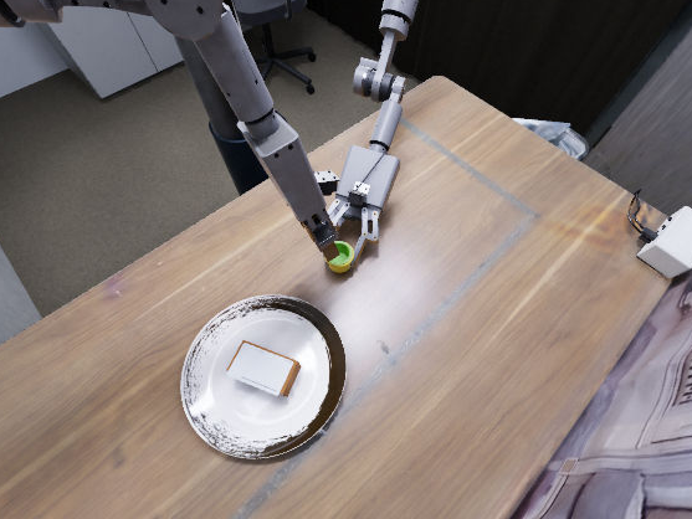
The actual length of the white card at (x=270, y=368) is close to three inches.
The estimated width of the white card at (x=270, y=368) is two inches.
The white card at (x=270, y=368) sits nineteen inches from the camera.
